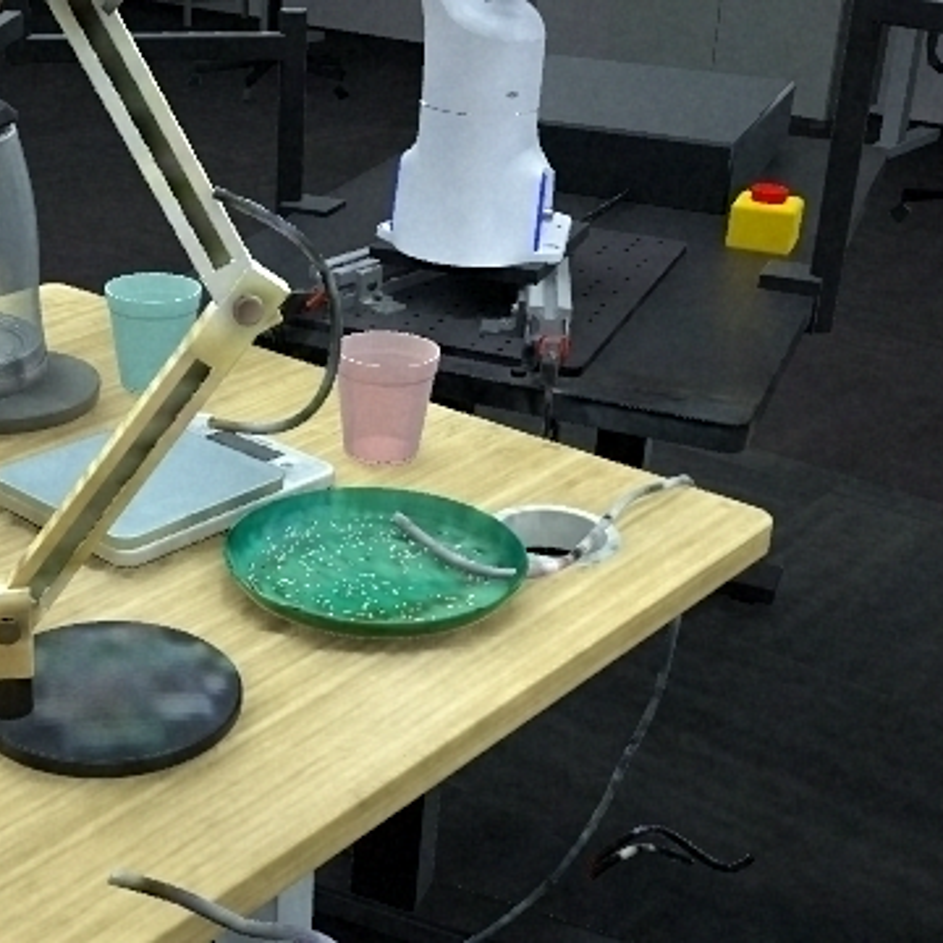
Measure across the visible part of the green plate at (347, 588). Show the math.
Real size ≈ 19.1 cm
Edge pixels: (225, 563), (528, 563)
Apparent size = 528 − 225 = 303 px
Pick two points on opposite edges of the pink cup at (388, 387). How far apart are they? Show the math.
Real size ≈ 10.3 cm
Edge pixels: (388, 333), (388, 465)
Apparent size = 465 − 333 = 132 px
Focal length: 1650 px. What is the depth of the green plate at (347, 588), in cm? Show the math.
Distance from the camera = focal length × real size ÷ apparent size = 1650 × 19.1 ÷ 303 = 104.0 cm
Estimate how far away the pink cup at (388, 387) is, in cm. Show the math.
Distance from the camera = focal length × real size ÷ apparent size = 1650 × 10.3 ÷ 132 = 128.8 cm
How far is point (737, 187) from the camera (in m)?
2.02
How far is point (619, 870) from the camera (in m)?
1.97
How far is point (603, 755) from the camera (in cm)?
219.1
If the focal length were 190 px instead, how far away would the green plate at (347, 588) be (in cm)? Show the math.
Distance from the camera = focal length × real size ÷ apparent size = 190 × 19.1 ÷ 303 = 12.0 cm
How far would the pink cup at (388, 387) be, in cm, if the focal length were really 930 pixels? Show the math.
Distance from the camera = focal length × real size ÷ apparent size = 930 × 10.3 ÷ 132 = 72.6 cm
